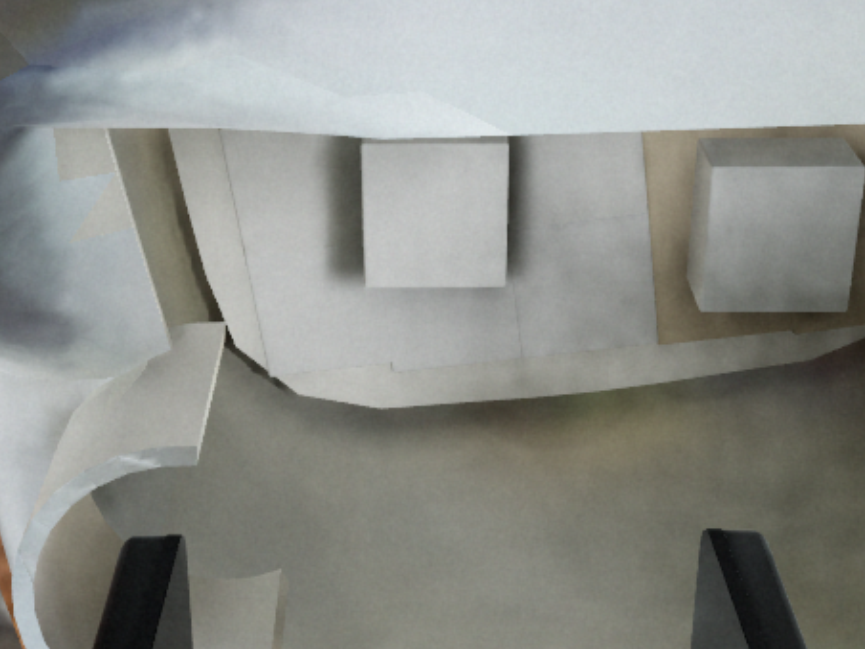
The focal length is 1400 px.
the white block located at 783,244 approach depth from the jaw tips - 25.1 cm.
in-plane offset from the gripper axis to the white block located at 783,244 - Right 11.2 cm and down 6.2 cm.
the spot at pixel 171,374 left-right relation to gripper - Left.
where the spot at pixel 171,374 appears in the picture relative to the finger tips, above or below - Above.
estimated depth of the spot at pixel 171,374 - 24.5 cm.
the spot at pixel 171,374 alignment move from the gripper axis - Left 4.5 cm and down 1.1 cm.
